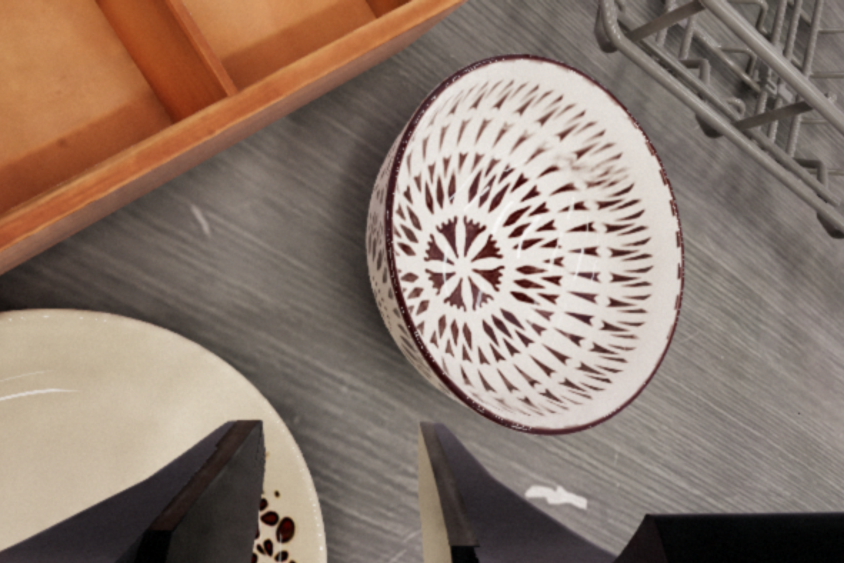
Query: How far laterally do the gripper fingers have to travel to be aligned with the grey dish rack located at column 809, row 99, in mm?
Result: 139 mm to the right
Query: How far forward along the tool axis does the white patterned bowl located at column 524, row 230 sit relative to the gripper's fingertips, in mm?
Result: Roughly 130 mm
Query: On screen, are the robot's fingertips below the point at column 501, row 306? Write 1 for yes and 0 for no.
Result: 1
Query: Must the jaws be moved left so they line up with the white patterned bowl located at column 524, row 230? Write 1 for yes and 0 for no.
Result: 0
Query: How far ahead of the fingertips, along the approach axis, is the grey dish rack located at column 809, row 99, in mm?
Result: Roughly 129 mm
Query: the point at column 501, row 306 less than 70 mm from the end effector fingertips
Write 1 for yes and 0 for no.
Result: 0
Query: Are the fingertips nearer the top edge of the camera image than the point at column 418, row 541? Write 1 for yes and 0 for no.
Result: 1
